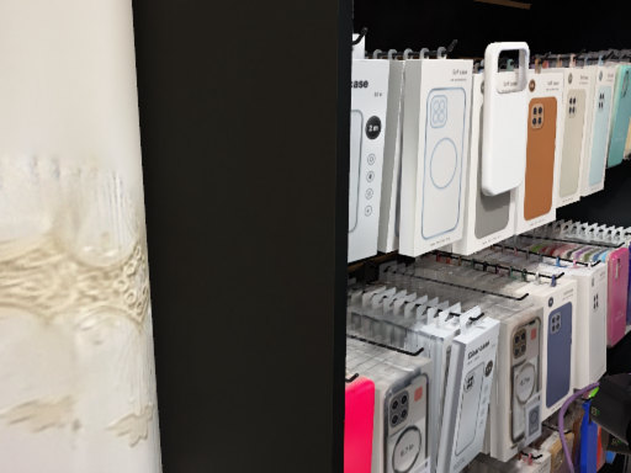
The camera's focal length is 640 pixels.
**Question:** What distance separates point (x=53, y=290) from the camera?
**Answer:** About 58.5 centimeters.

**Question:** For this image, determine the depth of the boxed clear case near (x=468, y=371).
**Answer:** About 72.0 centimeters.

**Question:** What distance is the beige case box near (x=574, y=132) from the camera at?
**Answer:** About 83.3 centimeters.

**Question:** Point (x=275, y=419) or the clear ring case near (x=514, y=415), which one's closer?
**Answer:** Point (x=275, y=419).

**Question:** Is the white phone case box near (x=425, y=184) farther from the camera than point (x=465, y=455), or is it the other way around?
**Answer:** Point (x=465, y=455).

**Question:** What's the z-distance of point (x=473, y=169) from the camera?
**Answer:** About 64.3 centimeters.

